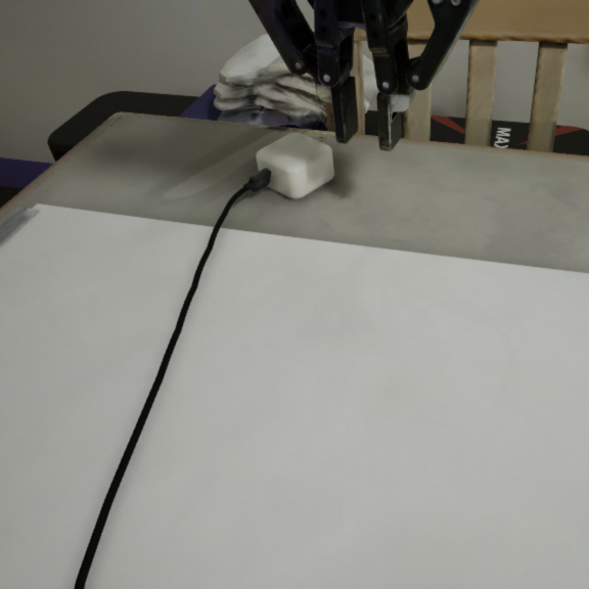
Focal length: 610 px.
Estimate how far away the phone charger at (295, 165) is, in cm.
46.6
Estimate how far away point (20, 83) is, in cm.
164.6
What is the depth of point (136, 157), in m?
0.51
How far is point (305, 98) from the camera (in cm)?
110.1
